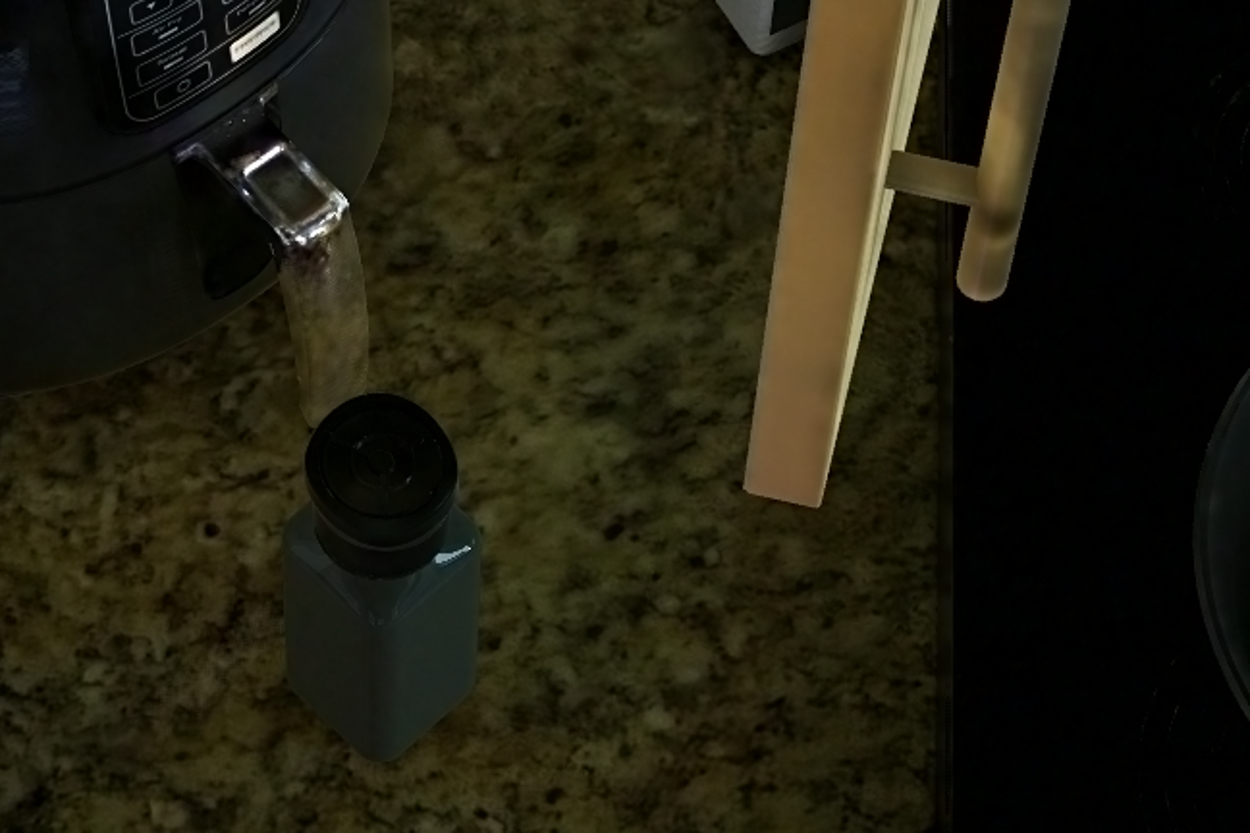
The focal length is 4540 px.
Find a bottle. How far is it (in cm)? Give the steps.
Location: (384, 575)
Edge pixels: (284, 577), (480, 577)
Apparent size = 480 - 284 = 196 px
Real size ≈ 7.1 cm
Distance from the camera = focal length × real size / apparent size = 4540 × 7.1 / 196 = 164.5 cm
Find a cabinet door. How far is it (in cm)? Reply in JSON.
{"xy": [851, 164], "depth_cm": 96.8}
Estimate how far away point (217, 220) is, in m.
1.714
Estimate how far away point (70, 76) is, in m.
1.581
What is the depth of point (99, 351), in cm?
172.4
